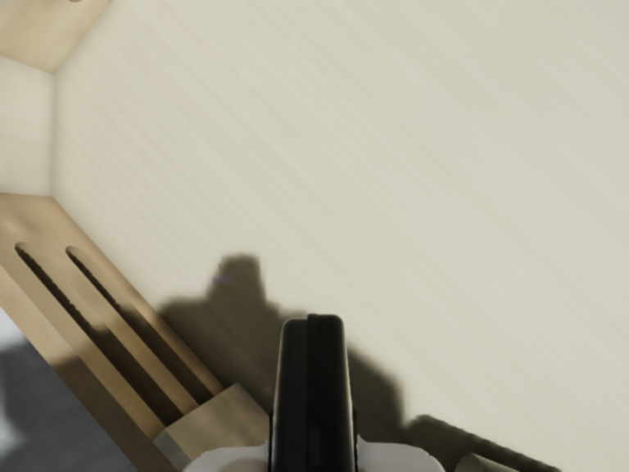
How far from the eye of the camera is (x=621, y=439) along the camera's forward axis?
17.2 centimetres

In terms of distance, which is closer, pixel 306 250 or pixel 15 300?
pixel 15 300

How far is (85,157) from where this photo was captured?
21.5 cm

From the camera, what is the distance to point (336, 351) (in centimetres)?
9.8

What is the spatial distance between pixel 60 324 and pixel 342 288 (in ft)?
0.273

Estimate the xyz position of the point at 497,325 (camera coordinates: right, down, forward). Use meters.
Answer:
(0.055, 0.027, 0.181)

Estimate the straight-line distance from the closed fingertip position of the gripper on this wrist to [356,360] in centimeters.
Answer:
8.1

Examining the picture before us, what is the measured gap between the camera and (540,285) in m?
0.177

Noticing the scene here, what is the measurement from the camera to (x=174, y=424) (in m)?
0.158

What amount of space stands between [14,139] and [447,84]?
5.56 inches

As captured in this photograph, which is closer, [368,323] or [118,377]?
[118,377]

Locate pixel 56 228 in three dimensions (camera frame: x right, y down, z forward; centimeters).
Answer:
(-8.6, -0.3, 20.3)

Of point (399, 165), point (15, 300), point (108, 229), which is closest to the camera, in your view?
point (15, 300)

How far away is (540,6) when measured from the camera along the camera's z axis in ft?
0.581

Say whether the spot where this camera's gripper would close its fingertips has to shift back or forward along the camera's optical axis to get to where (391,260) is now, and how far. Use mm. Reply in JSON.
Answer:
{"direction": "forward", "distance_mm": 75}

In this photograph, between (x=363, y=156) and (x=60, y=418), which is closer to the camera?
(x=363, y=156)

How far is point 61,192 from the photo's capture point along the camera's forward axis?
218mm

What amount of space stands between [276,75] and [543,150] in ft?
0.283

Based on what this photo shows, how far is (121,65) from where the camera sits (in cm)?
21.2

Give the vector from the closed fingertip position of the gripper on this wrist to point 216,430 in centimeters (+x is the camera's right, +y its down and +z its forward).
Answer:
(-2.8, 3.2, 5.7)

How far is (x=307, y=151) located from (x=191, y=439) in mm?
93

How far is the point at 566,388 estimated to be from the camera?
17.6 centimetres

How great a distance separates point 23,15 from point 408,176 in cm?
13.0

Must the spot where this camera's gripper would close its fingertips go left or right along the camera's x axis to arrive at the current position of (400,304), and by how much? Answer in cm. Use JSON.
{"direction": "right", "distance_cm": 2.6}

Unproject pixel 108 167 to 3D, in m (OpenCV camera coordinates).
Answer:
(-0.072, -0.024, 0.213)

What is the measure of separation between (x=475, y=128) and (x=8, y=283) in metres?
0.140

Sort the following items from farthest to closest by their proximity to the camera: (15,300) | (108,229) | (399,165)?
(108,229) > (399,165) > (15,300)
